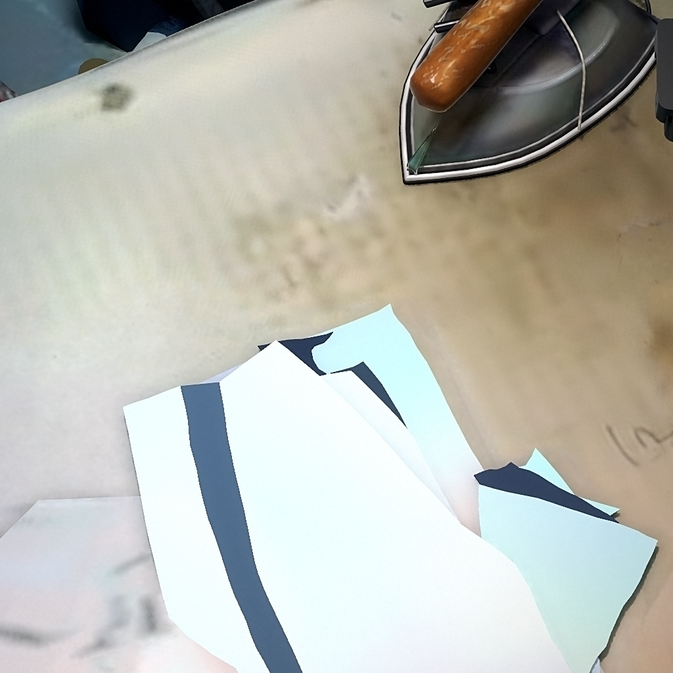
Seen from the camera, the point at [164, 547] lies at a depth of 1.42 m.
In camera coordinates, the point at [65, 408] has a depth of 1.48 m.
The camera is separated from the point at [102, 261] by 1.54 m.
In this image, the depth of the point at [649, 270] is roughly 1.53 m.
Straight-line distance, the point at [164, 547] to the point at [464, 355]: 0.22 m.
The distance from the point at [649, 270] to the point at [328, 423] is 0.23 m.
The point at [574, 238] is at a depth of 1.54 m.
